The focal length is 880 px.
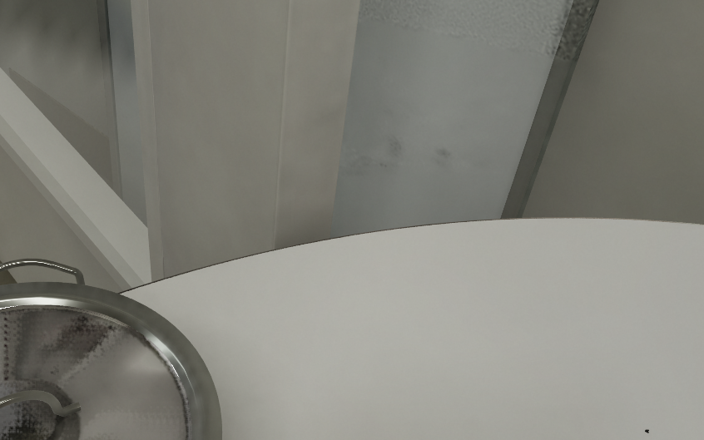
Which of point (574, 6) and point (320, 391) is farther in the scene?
point (574, 6)

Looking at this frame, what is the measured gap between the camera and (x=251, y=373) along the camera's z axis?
31.3 cm

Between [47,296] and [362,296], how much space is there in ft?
0.436

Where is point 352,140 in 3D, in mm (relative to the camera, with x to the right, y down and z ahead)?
(0, -84, 931)

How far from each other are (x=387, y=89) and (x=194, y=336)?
1.895 feet

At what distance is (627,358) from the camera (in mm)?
333

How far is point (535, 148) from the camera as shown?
78.3 cm

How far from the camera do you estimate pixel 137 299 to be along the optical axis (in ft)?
1.086

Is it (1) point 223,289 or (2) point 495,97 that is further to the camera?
(2) point 495,97

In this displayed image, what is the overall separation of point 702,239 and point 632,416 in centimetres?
10.7

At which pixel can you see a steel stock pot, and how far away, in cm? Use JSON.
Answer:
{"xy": [57, 265], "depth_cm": 26.4}

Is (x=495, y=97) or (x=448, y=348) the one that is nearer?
(x=448, y=348)

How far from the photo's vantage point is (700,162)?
0.714 meters

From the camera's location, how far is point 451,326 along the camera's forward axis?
336mm

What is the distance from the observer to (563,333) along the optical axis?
1.113 feet

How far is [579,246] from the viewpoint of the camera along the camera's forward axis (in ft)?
1.226

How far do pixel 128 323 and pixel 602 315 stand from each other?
0.633 feet

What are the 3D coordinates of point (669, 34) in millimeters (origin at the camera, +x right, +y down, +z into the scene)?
(247, -144, 674)
